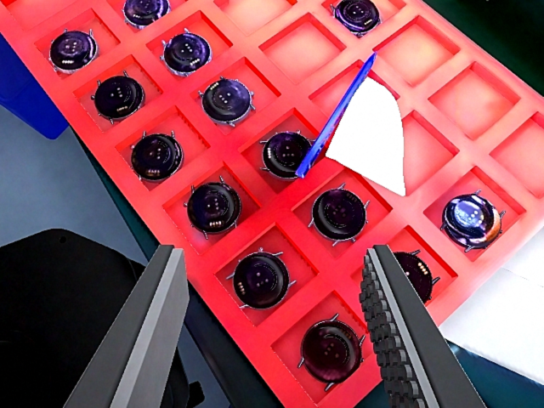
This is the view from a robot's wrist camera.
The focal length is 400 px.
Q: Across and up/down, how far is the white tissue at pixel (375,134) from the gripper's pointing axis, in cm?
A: 8.4 cm to the right; 2.1 cm down
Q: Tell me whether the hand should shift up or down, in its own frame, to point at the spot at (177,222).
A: Down
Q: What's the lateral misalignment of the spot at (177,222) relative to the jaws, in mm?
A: 78 mm to the left
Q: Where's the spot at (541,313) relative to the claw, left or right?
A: Right
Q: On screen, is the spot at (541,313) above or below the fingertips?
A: Below
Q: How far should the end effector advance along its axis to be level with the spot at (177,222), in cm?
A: Roughly 17.7 cm
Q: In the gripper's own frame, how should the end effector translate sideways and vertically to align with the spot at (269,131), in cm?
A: 0.3 cm to the left; 2.5 cm down
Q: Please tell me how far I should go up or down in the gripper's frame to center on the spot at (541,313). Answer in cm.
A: 14.2 cm down
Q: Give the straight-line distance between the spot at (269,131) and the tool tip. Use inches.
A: Roughly 9.2 in
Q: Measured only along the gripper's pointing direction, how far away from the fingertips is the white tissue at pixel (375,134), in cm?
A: Roughly 21.1 cm
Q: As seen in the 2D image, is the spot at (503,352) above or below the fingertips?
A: Below
